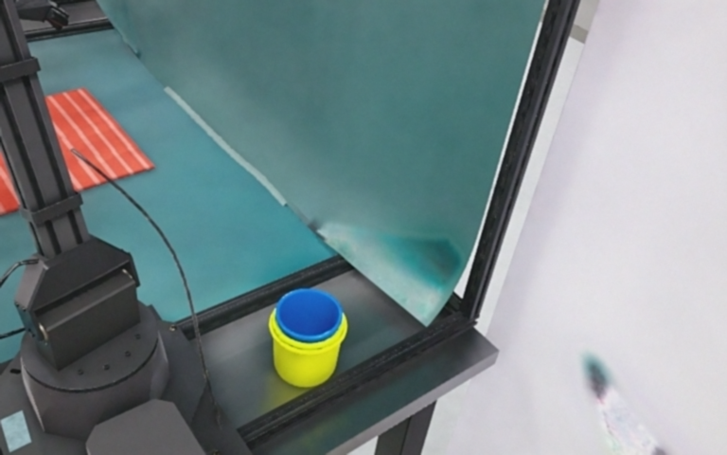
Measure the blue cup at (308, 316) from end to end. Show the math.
Physical size ≈ 7.2 cm
Endpoints: (275, 316), (342, 316)
Apparent size = 342 - 275 = 67 px
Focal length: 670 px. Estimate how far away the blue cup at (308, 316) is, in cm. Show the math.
Depth = focal length · physical size / apparent size = 670 · 7.2 / 67 = 72.0 cm
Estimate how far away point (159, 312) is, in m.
0.809
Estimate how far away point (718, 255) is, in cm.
60.2
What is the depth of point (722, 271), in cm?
60.4
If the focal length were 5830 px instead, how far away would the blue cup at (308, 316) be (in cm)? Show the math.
Depth = focal length · physical size / apparent size = 5830 · 7.2 / 67 = 626.5 cm
